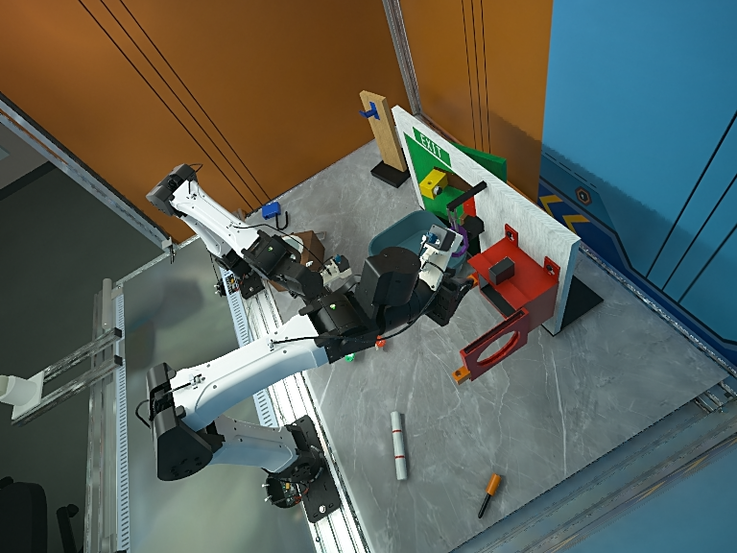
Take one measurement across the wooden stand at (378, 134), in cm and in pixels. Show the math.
Real span ≈ 27.9 cm
Opposite edges: (366, 91), (394, 187)
Span in pixels = √((394 − 366)² + (187 − 91)²) = 100 px
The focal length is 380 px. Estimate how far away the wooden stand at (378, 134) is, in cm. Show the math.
Distance = focal length × real span / span in pixels = 380 × 27.9 / 100 = 106.0 cm
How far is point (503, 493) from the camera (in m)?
0.669
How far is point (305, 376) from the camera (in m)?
0.915
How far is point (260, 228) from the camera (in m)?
1.267
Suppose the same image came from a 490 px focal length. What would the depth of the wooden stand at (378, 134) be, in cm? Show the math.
Distance = focal length × real span / span in pixels = 490 × 27.9 / 100 = 136.7 cm
